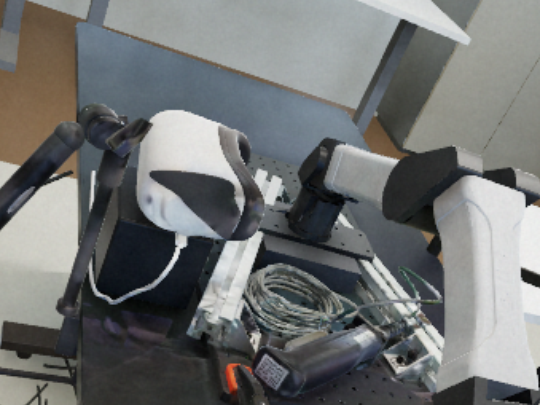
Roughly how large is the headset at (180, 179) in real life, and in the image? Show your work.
Physical span: about 11.6 cm
Opposite edges: (137, 179), (254, 179)
Apparent span = 254 - 137 = 117 px
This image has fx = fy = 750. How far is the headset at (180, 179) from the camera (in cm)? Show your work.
Depth = focal length * physical span / apparent span = 750 * 11.6 / 117 = 74.4 cm
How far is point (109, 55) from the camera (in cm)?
137.6
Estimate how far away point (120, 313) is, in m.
0.81
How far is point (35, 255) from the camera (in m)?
2.04
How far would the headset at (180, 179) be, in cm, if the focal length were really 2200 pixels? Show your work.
Depth = focal length * physical span / apparent span = 2200 * 11.6 / 117 = 218.1 cm
